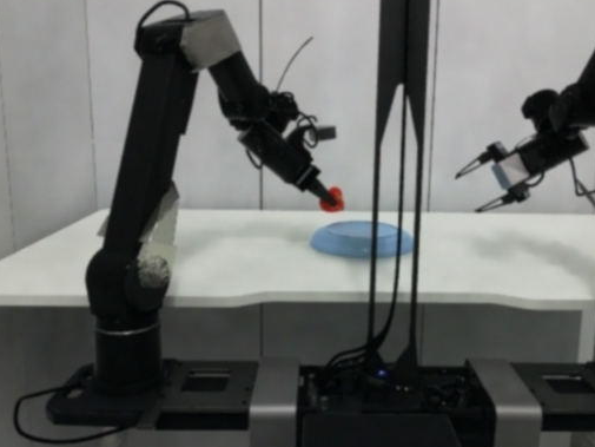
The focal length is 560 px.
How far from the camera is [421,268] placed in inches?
35.01

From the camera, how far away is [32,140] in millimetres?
1044

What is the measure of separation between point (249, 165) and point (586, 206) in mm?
818

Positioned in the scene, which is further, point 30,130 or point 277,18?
point 277,18

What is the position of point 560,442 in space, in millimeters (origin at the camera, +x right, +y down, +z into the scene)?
(688, 572, 1453)

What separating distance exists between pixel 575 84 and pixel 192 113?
2.754 ft

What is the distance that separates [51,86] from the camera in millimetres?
1117

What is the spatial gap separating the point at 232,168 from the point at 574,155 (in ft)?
2.489

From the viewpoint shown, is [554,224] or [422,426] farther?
[554,224]

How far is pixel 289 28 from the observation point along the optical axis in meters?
1.259

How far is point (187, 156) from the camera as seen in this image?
1338 millimetres

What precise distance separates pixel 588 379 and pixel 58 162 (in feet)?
3.341

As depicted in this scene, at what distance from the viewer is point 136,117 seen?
2.337ft

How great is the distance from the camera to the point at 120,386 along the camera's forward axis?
0.694m

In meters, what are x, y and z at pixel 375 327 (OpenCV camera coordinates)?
(0.196, 0.258, 1.407)

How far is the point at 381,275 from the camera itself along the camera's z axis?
85.4 cm

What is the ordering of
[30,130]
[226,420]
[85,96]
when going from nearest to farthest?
[226,420] → [30,130] → [85,96]
